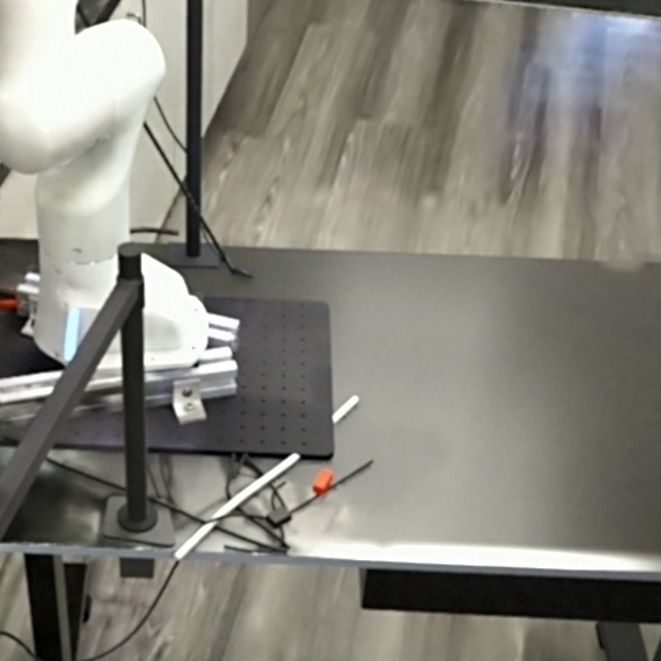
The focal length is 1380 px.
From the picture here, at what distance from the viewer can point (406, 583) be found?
5.555ft

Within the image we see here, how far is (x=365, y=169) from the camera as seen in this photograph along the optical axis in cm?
381.3

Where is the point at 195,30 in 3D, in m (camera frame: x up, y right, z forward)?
(0.382, -0.173, 1.770)

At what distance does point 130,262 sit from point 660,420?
78.3cm

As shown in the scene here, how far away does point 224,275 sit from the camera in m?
1.97

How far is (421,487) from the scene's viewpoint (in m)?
1.66

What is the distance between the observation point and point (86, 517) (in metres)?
1.58

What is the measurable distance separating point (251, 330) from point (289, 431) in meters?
0.20

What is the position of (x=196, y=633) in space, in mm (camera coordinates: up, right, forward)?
(-558, -245, 2513)

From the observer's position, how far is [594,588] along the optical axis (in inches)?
66.99

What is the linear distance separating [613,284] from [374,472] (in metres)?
0.54

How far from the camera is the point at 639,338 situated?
6.309ft

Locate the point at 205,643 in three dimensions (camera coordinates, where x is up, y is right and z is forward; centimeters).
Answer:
(-57.4, -22.9, 249.5)

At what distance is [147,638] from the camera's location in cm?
249.4

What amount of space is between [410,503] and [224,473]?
225 mm

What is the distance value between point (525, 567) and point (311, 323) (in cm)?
47.5

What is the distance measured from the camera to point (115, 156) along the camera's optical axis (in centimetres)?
158.3
